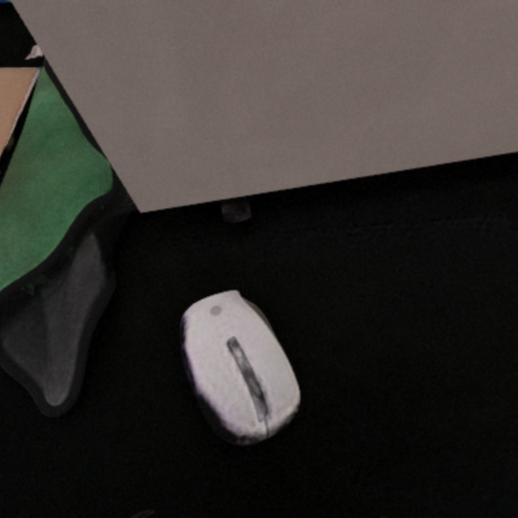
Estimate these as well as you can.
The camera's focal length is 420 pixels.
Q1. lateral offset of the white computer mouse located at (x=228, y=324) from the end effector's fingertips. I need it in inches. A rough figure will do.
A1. Left by 1 in.

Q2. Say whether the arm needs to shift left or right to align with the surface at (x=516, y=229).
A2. Right.

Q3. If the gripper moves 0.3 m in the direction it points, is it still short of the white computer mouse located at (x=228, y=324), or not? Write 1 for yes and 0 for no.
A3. 0

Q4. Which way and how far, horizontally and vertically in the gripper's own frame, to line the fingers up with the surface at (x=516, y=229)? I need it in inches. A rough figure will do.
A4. Right by 7 in, then up by 2 in.

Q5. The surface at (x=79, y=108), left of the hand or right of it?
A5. Left.

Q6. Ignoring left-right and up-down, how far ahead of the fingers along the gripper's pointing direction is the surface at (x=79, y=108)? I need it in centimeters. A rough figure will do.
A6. 11 cm.

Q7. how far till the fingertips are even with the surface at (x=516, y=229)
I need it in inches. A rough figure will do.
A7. 8 in.

